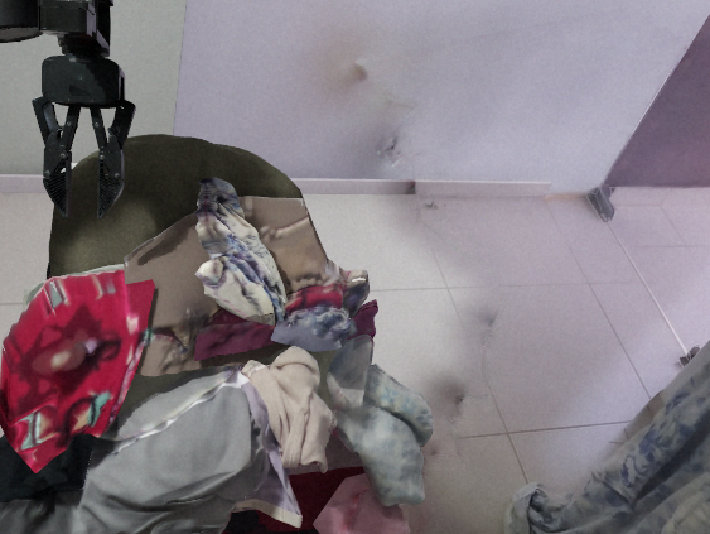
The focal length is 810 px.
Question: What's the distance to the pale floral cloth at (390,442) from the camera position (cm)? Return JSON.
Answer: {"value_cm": 100.0}

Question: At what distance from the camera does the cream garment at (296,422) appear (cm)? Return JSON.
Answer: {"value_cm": 86.4}

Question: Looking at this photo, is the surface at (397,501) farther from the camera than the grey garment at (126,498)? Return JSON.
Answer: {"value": true}

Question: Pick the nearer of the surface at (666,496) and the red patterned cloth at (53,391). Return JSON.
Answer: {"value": "red patterned cloth at (53,391)"}

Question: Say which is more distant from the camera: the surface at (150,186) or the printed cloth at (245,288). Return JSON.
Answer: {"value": "surface at (150,186)"}

